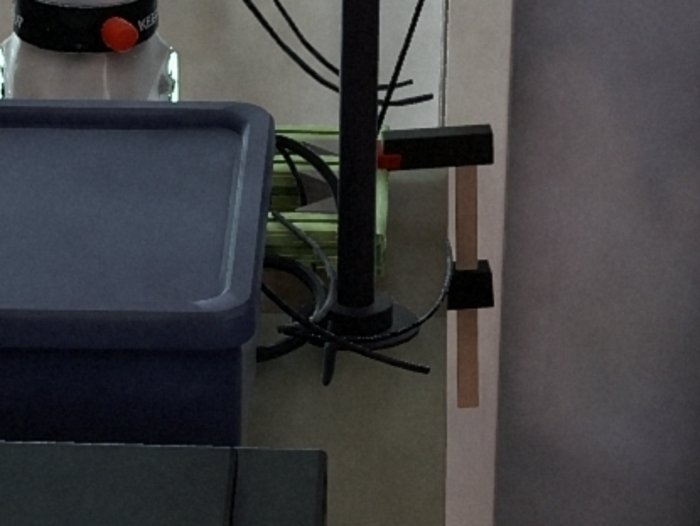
From the viewpoint of this photo, the spot at (535, 108) is 394 centimetres away.
The spot at (252, 204) and the spot at (584, 405) are 91 centimetres apart.
Seen from the camera, of the spot at (584, 405) and the spot at (252, 204) the further one is the spot at (584, 405).
The spot at (248, 140) appears at a camera distance of 331 centimetres.
The range from the camera to the spot at (348, 321) is 339 centimetres.
The z-distance from the camera to the spot at (171, 348) is 301 centimetres.
The camera depth at the spot at (245, 144) is 331 centimetres.
